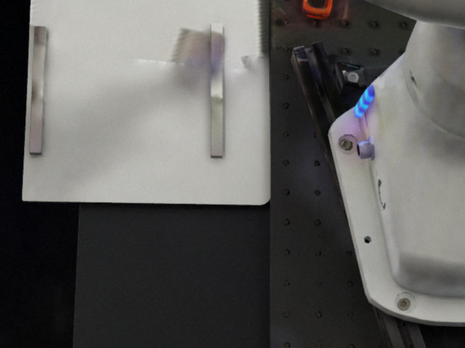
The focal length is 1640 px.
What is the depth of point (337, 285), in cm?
131.3
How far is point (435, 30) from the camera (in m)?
1.115
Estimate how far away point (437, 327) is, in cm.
130.2
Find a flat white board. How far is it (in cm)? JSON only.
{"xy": [118, 84], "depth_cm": 138.0}
